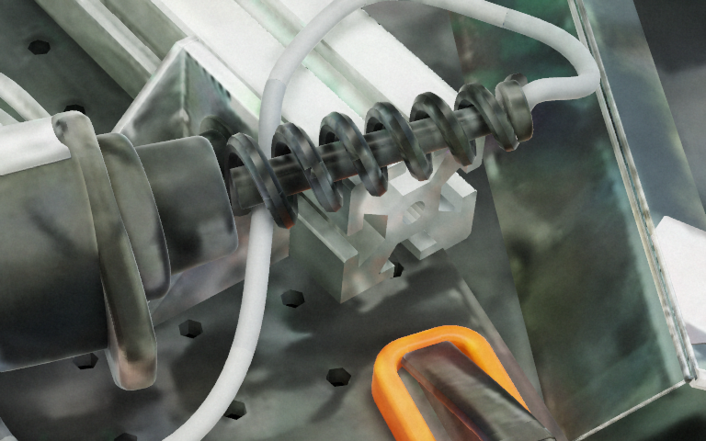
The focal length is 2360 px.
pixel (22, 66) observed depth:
23.4 inches
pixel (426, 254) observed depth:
21.9 inches
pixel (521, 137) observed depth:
19.9 inches
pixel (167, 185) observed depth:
19.3 inches
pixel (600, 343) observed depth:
21.4 inches
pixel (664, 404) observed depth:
20.8 inches
